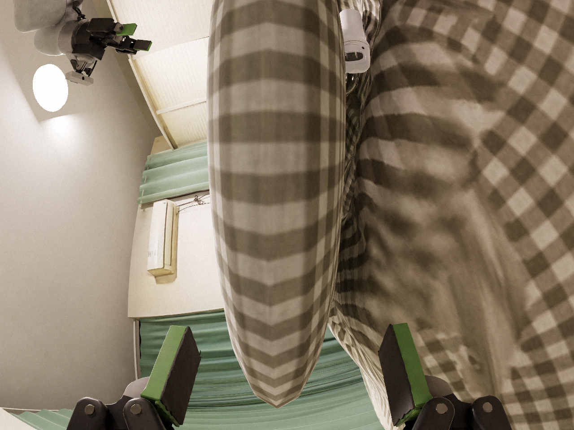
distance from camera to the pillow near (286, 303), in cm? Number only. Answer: 10.3
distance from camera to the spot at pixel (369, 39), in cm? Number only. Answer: 28.5
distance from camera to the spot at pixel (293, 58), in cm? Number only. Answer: 7.5
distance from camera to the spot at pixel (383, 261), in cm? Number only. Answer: 14.7
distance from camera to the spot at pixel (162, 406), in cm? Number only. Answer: 6.2
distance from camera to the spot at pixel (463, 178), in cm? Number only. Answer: 9.8
